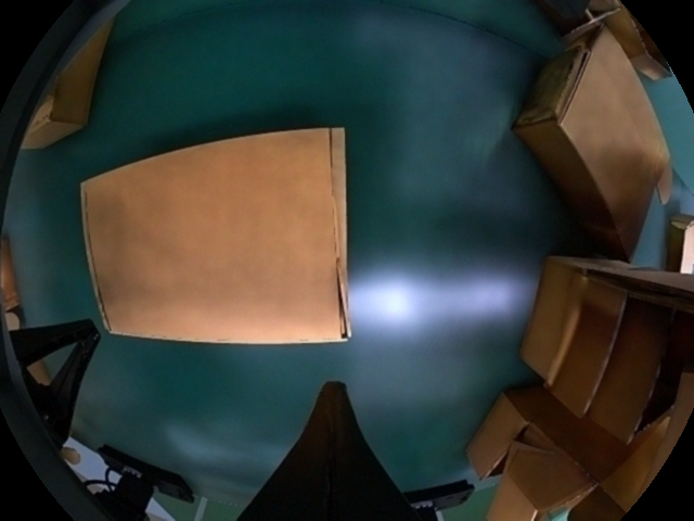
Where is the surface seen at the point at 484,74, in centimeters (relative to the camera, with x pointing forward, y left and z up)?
(16.1, -11.8, 16.0)

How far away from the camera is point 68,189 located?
0.502 ft

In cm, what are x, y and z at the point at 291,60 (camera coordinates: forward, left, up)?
(15.3, 4.2, 15.1)

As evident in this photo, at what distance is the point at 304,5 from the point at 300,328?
0.811 ft

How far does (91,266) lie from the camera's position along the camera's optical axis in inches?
4.80

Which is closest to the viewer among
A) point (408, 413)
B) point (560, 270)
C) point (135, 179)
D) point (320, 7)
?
point (135, 179)

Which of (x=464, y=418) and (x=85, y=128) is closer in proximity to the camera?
(x=85, y=128)

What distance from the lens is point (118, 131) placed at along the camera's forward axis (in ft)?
0.490

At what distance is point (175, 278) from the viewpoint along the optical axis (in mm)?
126

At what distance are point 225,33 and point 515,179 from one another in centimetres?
27.8

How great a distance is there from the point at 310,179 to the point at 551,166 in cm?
20.8

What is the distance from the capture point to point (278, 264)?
12.8cm

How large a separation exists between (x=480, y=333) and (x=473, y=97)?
209mm

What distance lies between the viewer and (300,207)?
4.88 inches

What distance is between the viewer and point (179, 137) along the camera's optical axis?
0.521ft

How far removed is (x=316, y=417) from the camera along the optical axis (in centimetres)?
6.6

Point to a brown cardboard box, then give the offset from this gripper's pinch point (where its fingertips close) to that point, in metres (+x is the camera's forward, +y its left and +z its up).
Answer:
(269, 208), offset (0.032, 0.033, 0.076)

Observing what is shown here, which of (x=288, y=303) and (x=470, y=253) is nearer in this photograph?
(x=288, y=303)
